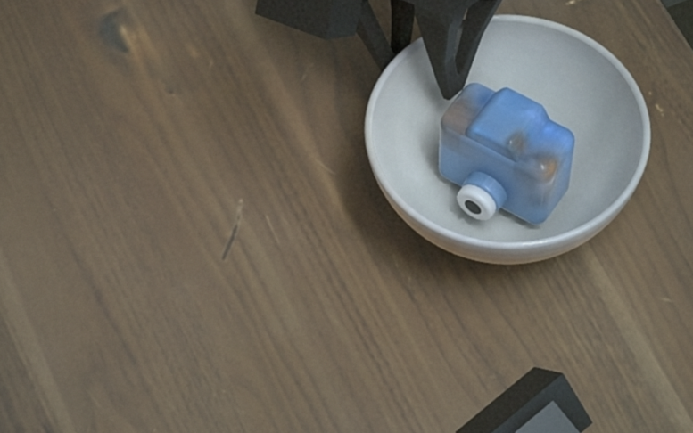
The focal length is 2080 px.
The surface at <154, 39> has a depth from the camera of 46 inches.
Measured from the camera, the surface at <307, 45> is 45 inches away.
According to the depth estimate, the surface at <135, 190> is 44 inches from the camera.
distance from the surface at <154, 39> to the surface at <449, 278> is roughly 9 inches
